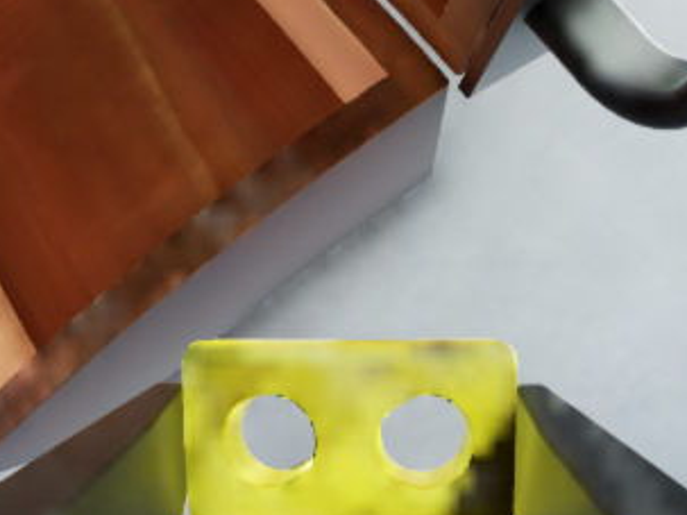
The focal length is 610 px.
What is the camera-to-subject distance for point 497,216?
6.81 inches

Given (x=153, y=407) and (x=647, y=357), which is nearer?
(x=153, y=407)

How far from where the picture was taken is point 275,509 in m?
0.075

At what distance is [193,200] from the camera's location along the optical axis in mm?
173

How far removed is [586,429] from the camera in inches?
2.46

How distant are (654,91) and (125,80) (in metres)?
0.157

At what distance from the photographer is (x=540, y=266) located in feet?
0.557

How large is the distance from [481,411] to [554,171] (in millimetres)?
118

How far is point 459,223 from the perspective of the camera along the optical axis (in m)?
0.174

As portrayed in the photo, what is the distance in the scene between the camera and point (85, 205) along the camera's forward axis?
0.177 meters

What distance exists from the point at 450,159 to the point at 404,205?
1.9cm

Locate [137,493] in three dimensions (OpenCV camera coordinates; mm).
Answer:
(-24, 26, 62)

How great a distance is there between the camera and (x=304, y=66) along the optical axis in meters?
0.176

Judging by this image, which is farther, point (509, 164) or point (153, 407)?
point (509, 164)

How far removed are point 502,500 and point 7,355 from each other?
0.144 meters

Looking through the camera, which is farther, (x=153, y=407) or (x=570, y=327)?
(x=570, y=327)

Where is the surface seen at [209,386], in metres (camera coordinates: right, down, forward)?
(-0.018, 0.017, 0.078)
